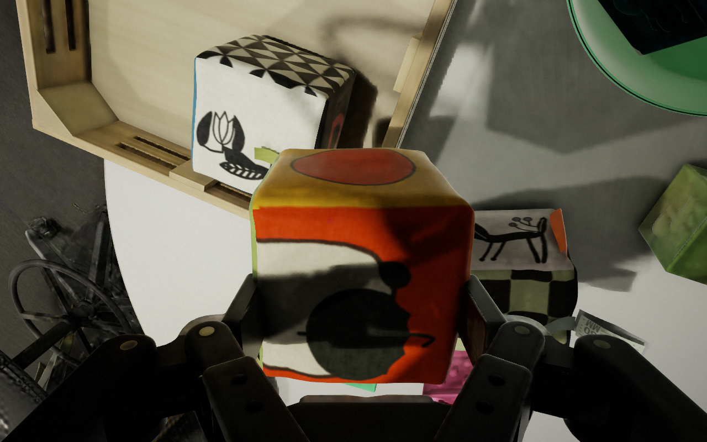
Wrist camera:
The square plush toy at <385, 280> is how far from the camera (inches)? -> 5.6 in
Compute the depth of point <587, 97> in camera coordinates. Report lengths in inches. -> 10.5 in
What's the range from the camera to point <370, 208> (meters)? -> 0.134 m
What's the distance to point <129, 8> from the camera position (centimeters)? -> 31.5 cm
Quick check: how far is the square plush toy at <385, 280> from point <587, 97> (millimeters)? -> 213 mm
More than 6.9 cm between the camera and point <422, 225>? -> yes
